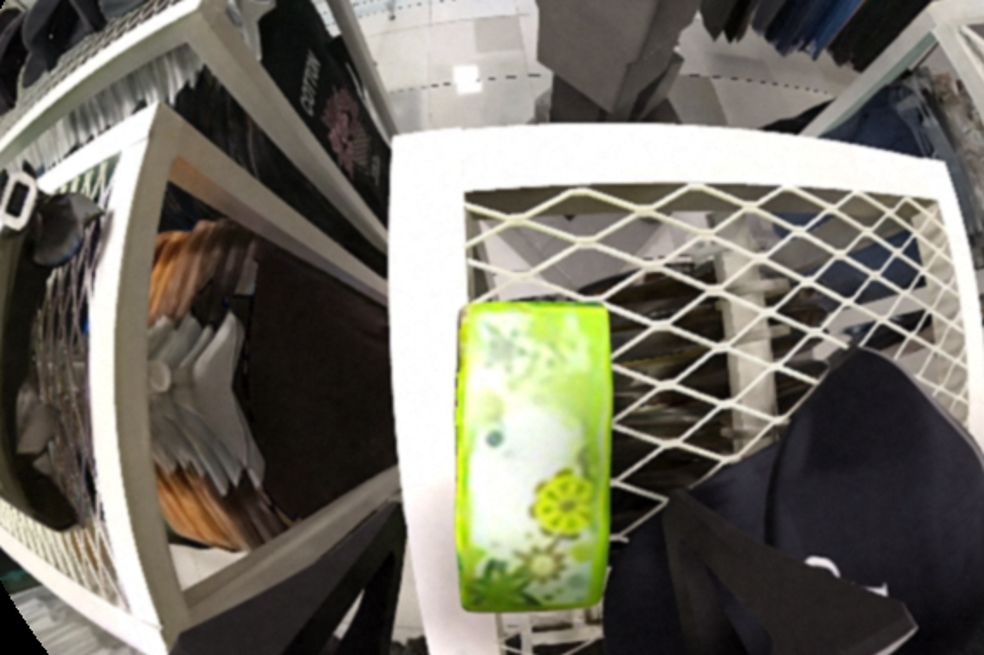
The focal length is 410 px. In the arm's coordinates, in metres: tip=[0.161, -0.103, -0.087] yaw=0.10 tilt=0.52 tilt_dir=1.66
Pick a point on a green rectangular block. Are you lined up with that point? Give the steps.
Green rectangular block: pixel (530, 349)
Where the gripper would land: (534, 508)
Gap right in the image ~ -0.001 m
Gap up in the image ~ 0.049 m
Image right, in the arm's axes = (cos(yaw), sin(yaw)) = (cos(0.10), sin(0.10)) = (0.995, 0.100)
Image up, in the arm's axes = (-sin(yaw), cos(yaw)) = (-0.100, 0.995)
Move = gap right * image right + gap up * image up = -0.001 * (0.995, 0.100) + 0.049 * (-0.100, 0.995) = (-0.006, 0.049) m
Target = tip + move = (0.161, -0.103) + (-0.006, 0.049) = (0.155, -0.054) m
Distance to move = sqrt((-0.006)**2 + 0.049**2) = 0.049 m
Lined up (within 0.02 m)? 0.049 >= 0.02, so no
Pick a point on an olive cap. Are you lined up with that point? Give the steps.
Olive cap: pixel (64, 210)
Where the gripper would land: (534, 508)
Gap right in the image ~ -0.297 m
Gap up in the image ~ 0.122 m
Image right, in the arm's axes = (cos(yaw), sin(yaw)) = (cos(0.10), sin(0.10)) = (0.995, 0.100)
Image up, in the arm's axes = (-sin(yaw), cos(yaw)) = (-0.100, 0.995)
Move = gap right * image right + gap up * image up = -0.297 * (0.995, 0.100) + 0.122 * (-0.100, 0.995) = (-0.308, 0.092) m
Target = tip + move = (0.161, -0.103) + (-0.308, 0.092) = (-0.147, -0.011) m
Distance to move = sqrt((-0.308)**2 + 0.092**2) = 0.321 m
Lined up (within 0.02 m)? 0.321 >= 0.02, so no
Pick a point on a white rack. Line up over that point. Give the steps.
White rack: pixel (432, 182)
Where the gripper would land: (534, 508)
Gap right in the image ~ -0.043 m
Gap up in the image ~ 0.124 m
Image right, in the arm's axes = (cos(yaw), sin(yaw)) = (cos(0.10), sin(0.10)) = (0.995, 0.100)
Image up, in the arm's axes = (-sin(yaw), cos(yaw)) = (-0.100, 0.995)
Move = gap right * image right + gap up * image up = -0.043 * (0.995, 0.100) + 0.124 * (-0.100, 0.995) = (-0.055, 0.119) m
Target = tip + move = (0.161, -0.103) + (-0.055, 0.119) = (0.106, 0.016) m
Distance to move = sqrt((-0.055)**2 + 0.119**2) = 0.131 m
Lined up already (within 0.02 m)? 0.131 >= 0.02, so no
